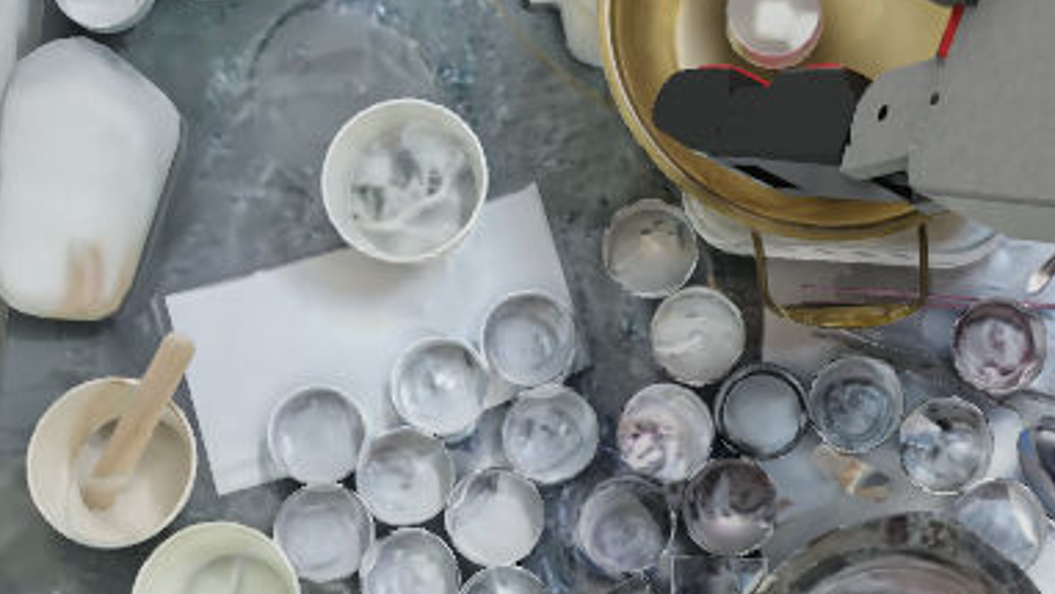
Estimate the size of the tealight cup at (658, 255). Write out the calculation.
Actual size ≈ 4.2 cm
Edges: (616, 213), (684, 281)
Size in the image = sqrt((684 - 616)^2 + (281 - 213)^2) = 96 px
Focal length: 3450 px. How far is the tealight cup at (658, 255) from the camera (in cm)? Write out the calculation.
Distance = focal length * actual size / size in the image = 3450 * 4.2 / 96 = 150.9 cm
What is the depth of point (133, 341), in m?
1.50
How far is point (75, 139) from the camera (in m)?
1.47
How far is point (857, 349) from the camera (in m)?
1.50
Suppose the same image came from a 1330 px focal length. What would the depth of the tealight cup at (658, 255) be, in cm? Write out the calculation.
Distance = focal length * actual size / size in the image = 1330 * 4.2 / 96 = 58.2 cm
